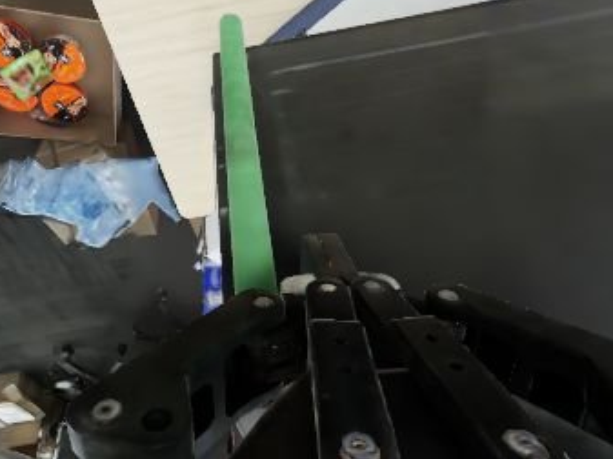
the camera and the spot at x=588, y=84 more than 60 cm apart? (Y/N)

N

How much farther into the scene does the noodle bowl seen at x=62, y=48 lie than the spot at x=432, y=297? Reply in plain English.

The noodle bowl seen at x=62, y=48 is 114.6 cm farther back.

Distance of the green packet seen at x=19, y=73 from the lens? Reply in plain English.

127.4 cm.

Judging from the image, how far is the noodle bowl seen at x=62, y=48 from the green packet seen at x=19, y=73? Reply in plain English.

They're about 15.5 cm apart.

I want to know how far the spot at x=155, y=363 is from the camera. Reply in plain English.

Somewhere near 9.3 cm.

